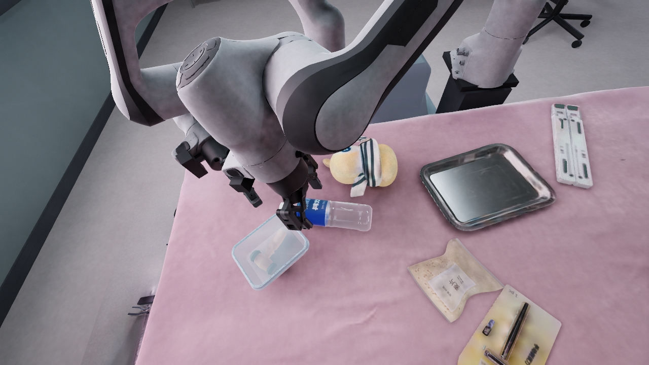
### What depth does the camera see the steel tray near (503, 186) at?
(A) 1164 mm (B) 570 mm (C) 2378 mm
(B) 570 mm

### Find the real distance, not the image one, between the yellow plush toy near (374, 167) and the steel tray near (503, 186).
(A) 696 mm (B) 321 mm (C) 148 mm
(B) 321 mm

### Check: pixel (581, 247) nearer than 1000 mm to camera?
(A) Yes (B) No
(A) Yes

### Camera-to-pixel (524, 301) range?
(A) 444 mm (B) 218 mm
(A) 444 mm

